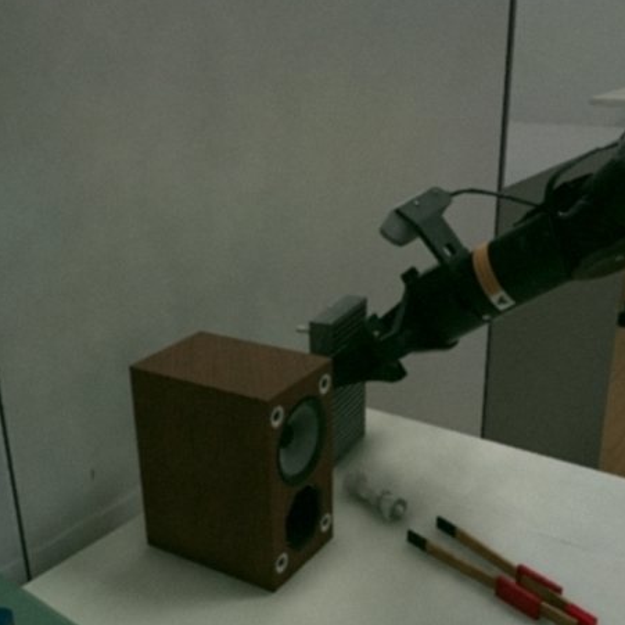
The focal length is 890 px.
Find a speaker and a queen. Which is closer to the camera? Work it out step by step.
Speaker: at (221, 406), depth ~ 60.1 cm
Queen: at (391, 506), depth ~ 70.8 cm
Compare the depths: 60.1 < 70.8
Answer: speaker
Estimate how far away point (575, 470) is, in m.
0.783
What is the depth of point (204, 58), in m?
0.724
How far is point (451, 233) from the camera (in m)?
0.725
